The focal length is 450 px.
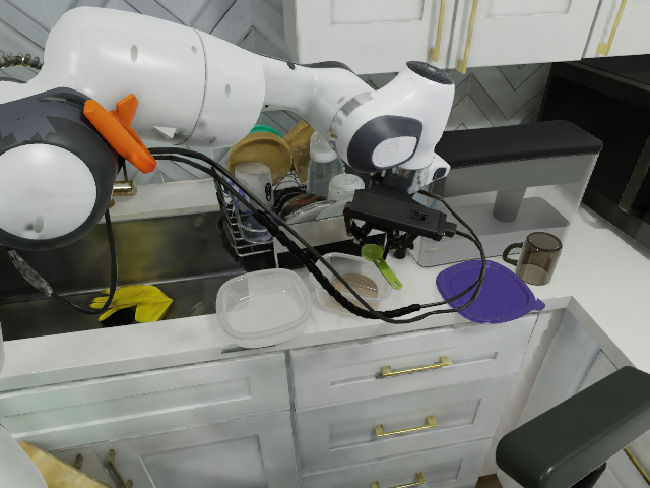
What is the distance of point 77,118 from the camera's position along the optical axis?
0.316 metres

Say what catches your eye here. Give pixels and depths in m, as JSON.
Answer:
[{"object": "drawer", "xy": [478, 408], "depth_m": 1.109}, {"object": "clear plastic container", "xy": [247, 302], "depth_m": 0.894}, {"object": "transparent brown mug", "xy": [539, 259], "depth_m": 0.885}, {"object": "yellow rubber glove", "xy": [154, 306], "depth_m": 1.205}, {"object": "green measuring spoon", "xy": [376, 256], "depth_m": 0.835}]

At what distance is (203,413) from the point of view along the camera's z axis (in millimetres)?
932

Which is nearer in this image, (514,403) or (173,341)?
(173,341)

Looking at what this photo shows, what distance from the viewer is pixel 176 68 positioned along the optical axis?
14.74 inches

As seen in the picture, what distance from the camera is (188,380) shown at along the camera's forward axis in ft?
2.834

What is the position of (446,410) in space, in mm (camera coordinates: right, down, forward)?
(299, 409, 1102)

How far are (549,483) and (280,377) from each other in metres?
0.673

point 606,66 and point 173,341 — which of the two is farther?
point 606,66

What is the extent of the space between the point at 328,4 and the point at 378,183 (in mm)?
349

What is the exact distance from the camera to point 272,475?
1.125 m

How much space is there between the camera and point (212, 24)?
106.7cm

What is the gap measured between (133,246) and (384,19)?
85.1 cm

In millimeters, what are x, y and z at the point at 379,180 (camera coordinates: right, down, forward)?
(83, -97, 681)

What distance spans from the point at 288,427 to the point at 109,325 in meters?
0.545

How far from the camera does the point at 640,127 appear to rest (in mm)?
955

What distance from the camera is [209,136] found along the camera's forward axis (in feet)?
1.395
